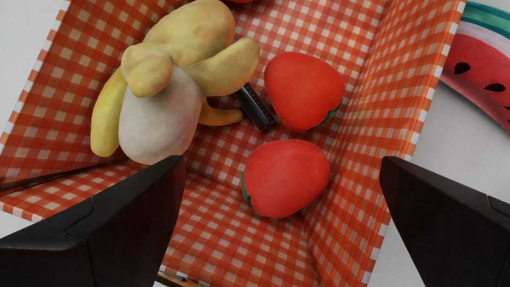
Width of the red plush at (274, 175) please. In meters, please. Number only. 0.056
I need to know which of the strawberry plush at (307, 86) and the banana plush at (163, 84) is farther from the camera. strawberry plush
What would you say the width of the strawberry plush at (307, 86) is? In meters, please. Number only. 0.046
The red plush at (274, 175) or the black bar at (249, 100), farther from camera? black bar
